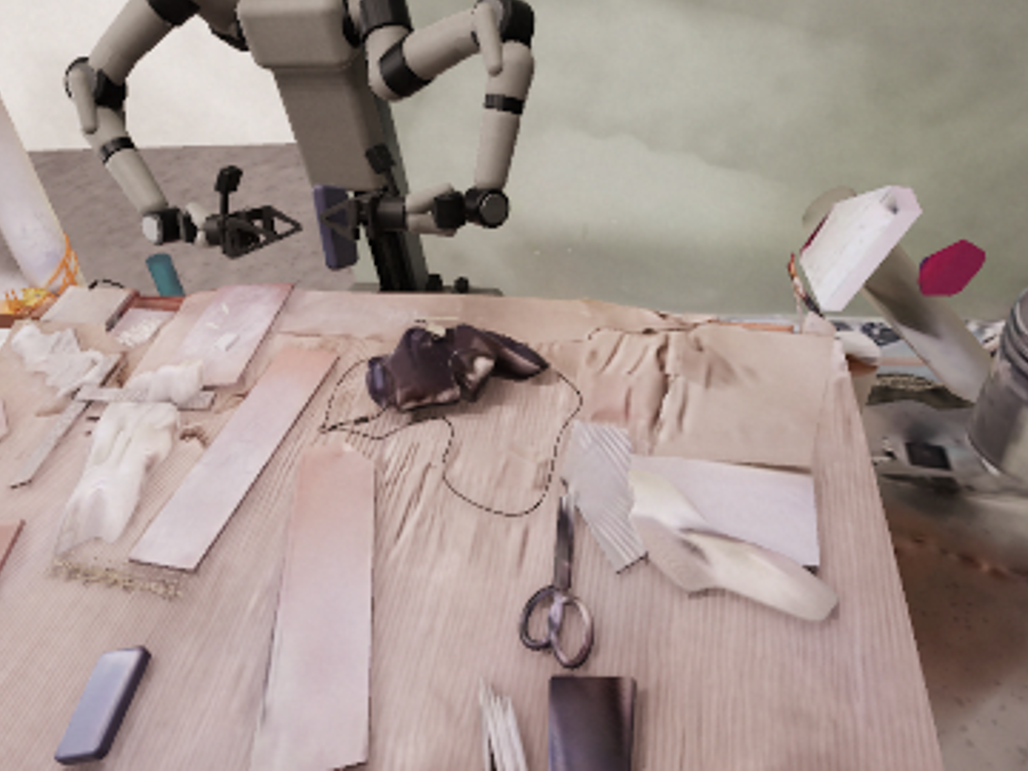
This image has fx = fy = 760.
The direct distance between the pale pink board @ (324, 629) and the long pinkish board @ (264, 429) works out to 39.1 cm.
